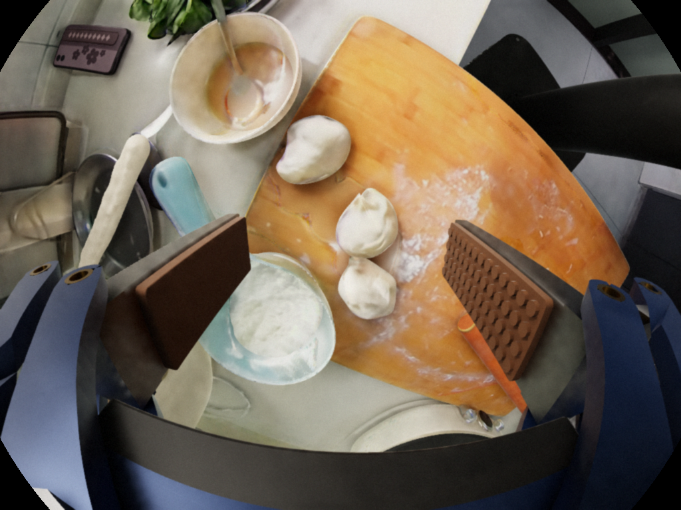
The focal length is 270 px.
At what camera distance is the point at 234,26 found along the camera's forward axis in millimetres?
181

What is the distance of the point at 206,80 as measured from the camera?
226mm

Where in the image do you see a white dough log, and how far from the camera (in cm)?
(114,212), 25.0 cm

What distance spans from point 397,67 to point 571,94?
454 mm

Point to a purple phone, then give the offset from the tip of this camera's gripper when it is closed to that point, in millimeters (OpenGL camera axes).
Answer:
(112, 59), offset (-330, 276, -107)

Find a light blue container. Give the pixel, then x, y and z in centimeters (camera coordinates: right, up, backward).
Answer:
(267, 372), at (-8.5, -13.8, -28.2)

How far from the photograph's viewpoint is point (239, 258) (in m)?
0.08

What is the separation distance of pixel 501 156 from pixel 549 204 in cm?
9.8

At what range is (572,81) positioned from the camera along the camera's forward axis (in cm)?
77.5

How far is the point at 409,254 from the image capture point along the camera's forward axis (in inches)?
11.56

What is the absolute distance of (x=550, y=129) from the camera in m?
0.43

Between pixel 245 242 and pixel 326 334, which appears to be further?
pixel 326 334

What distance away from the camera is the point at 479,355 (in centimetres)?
31.5

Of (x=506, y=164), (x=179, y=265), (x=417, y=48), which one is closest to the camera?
(x=179, y=265)

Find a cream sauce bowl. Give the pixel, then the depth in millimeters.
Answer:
(249,113), 241 millimeters

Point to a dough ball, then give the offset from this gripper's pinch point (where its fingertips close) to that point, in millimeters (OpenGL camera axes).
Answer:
[374,283], offset (33, -36, -178)

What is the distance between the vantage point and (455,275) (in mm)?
80

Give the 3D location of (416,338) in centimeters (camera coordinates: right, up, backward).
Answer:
(10.2, -11.2, -33.7)

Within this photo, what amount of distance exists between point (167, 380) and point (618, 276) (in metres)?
0.72

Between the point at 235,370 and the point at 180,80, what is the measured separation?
1.059ft

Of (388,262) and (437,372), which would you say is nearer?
(388,262)

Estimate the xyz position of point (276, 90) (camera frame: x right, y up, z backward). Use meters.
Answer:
(-0.066, 0.169, -0.232)
